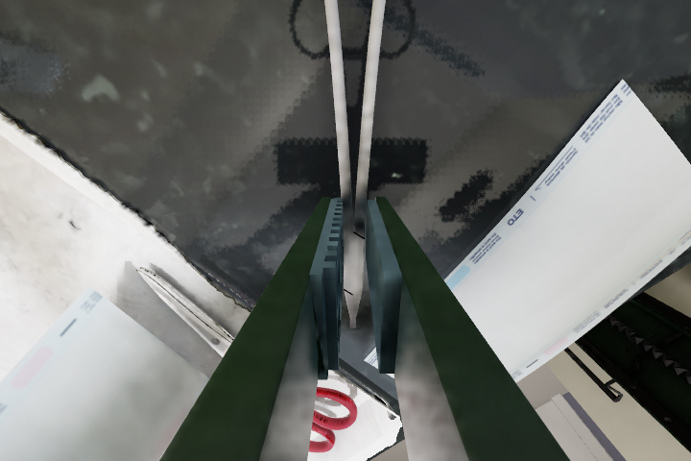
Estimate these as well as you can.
lateral move to align with the red-handled scissors at [167, 292] (cm; use signs: + is right) ... -12.0
lateral move to align with the point at [44, 169] (cm; positive means right) ... -17.4
lateral move to align with the point at [345, 418] (cm; count right as positive) ... -0.5
lateral move to align with the point at [11, 251] (cm; positive means right) ... -22.0
